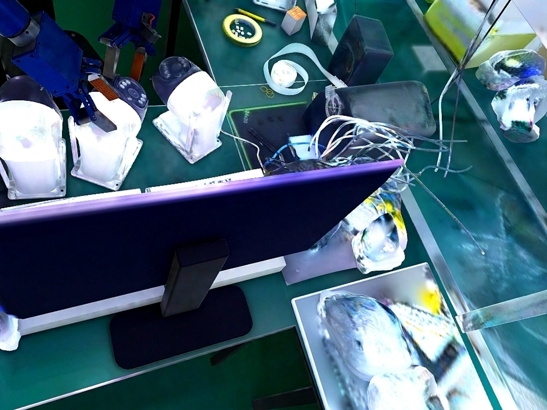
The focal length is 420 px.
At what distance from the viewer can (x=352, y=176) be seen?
583mm

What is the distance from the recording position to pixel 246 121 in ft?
3.505

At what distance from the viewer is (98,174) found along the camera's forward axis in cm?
84.7

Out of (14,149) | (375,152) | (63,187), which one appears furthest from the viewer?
(375,152)

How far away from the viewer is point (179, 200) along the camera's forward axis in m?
0.484

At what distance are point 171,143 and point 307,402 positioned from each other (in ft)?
2.349

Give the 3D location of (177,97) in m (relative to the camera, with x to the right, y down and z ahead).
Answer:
(-0.194, -0.218, 0.846)

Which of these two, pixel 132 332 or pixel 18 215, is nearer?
pixel 18 215

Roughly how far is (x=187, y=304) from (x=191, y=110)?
384mm

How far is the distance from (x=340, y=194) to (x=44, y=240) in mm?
378

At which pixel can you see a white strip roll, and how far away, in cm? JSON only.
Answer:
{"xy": [287, 78], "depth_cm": 115.8}

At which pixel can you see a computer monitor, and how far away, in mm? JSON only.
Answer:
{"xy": [140, 228], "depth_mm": 492}

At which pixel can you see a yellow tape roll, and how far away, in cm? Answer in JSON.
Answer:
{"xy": [253, 39], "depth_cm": 120.5}

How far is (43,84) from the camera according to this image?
60.8 centimetres

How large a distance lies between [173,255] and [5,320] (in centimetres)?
26.4

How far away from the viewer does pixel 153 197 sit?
467 millimetres

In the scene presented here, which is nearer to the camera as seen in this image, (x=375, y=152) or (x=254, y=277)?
(x=254, y=277)

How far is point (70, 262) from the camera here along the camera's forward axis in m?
0.513

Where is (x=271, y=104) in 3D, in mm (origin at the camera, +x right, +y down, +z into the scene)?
(-5, -271, 1123)

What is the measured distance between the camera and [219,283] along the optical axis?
82.3 cm
